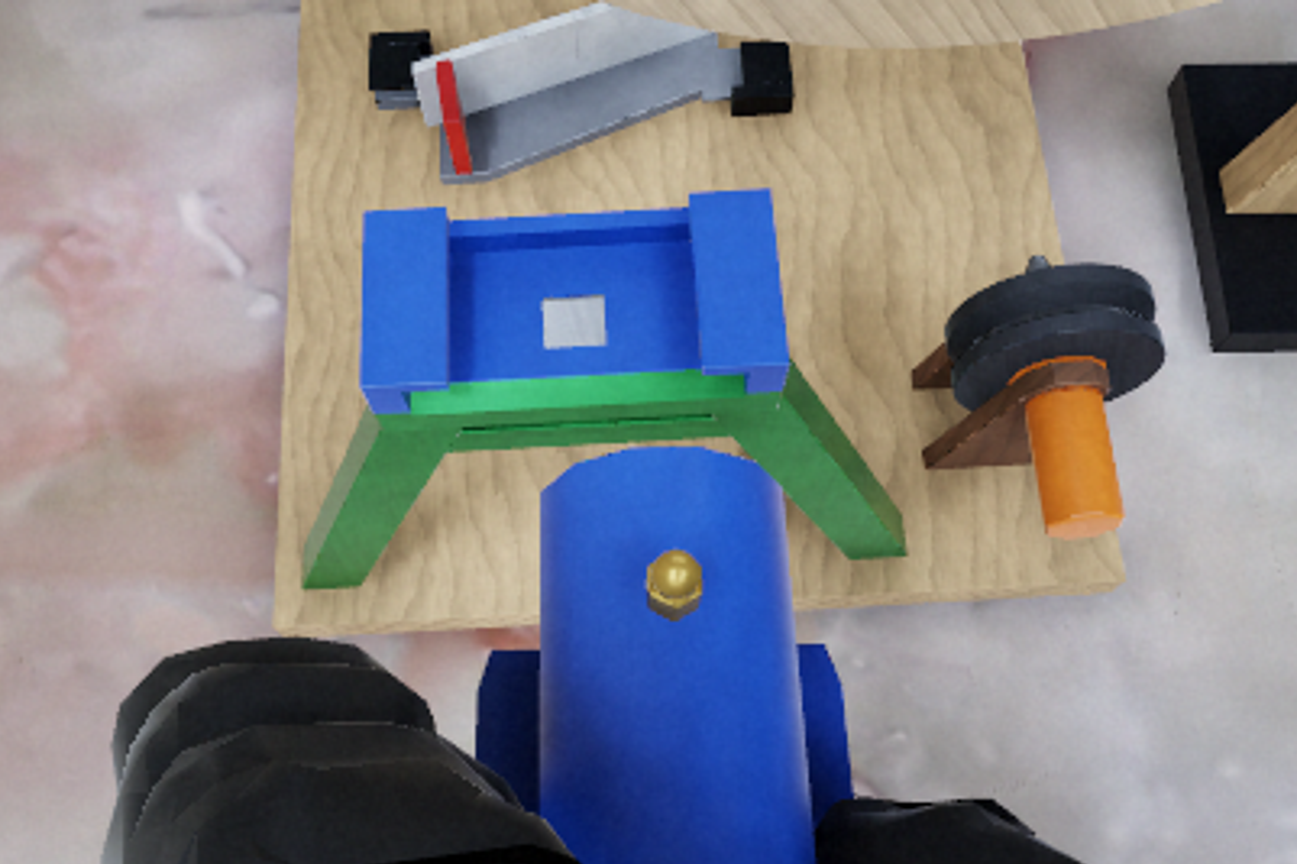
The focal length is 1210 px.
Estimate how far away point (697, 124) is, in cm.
30.1
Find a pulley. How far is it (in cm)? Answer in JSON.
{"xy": [1013, 331], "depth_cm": 22.6}
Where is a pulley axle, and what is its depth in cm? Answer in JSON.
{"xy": [1094, 490], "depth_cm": 22.4}
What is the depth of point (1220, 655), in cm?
26.7
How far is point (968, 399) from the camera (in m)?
0.248
